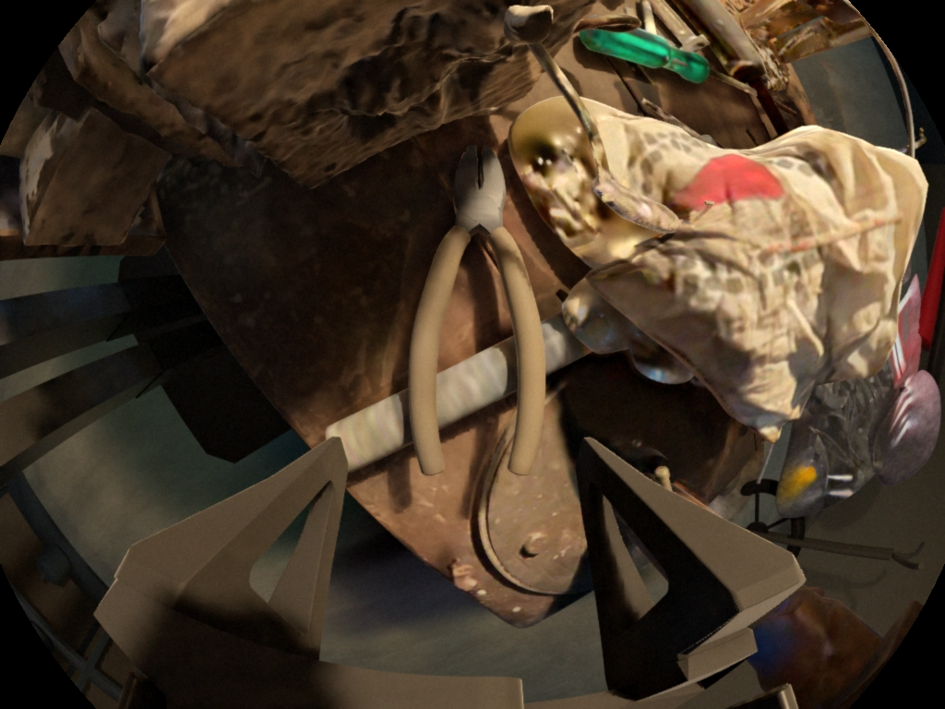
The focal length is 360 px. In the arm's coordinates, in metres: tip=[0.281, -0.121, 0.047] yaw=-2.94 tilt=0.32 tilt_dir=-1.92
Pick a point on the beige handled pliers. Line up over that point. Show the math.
Beige handled pliers: pixel (488, 215)
Spot straight below the gripper: (440, 387)
Error right in the image: about 0.025 m
Error up in the image: about 0.086 m
Image right, in the arm's axes = (cos(yaw), sin(yaw)) = (cos(-2.94), sin(-2.94)) = (-0.980, -0.200)
Image up, in the arm's axes = (-sin(yaw), cos(yaw)) = (0.200, -0.980)
Move = error right * image right + error up * image up = 0.025 * (-0.980, -0.200) + 0.086 * (0.200, -0.980) = (-0.007, -0.089) m
New position = tip + move = (0.281, -0.121) + (-0.007, -0.089) = (0.274, -0.210) m
Length of the move = sqrt((-0.007)^2 + (-0.089)^2) = 0.089 m
Already lined up (within 0.02 m)? 0.089 >= 0.02, so no
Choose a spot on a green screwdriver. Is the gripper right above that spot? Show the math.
Green screwdriver: pixel (693, 68)
Spot straight below the gripper: (440, 387)
Error right in the image: about 0.179 m
Error up in the image: about 0.224 m
Image right, in the arm's axes = (cos(yaw), sin(yaw)) = (cos(-2.94), sin(-2.94)) = (-0.980, -0.200)
Image up, in the arm's axes = (-sin(yaw), cos(yaw)) = (0.200, -0.980)
Move = error right * image right + error up * image up = 0.179 * (-0.980, -0.200) + 0.224 * (0.200, -0.980) = (-0.131, -0.255) m
New position = tip + move = (0.281, -0.121) + (-0.131, -0.255) = (0.150, -0.376) m
Length of the move = sqrt((-0.131)^2 + (-0.255)^2) = 0.287 m
Lined up (within 0.02 m)? 0.287 >= 0.02, so no
